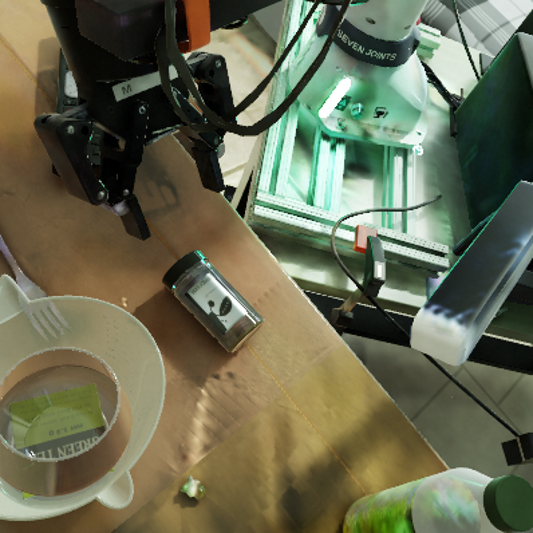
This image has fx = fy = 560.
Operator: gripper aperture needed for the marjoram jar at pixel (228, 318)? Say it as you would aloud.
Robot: Forty-two millimetres
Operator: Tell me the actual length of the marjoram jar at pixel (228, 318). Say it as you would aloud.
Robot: Ninety-five millimetres
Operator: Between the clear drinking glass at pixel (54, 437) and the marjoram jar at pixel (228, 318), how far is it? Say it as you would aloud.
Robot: One hundred sixty millimetres
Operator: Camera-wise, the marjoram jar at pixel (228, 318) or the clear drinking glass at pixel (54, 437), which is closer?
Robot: The clear drinking glass
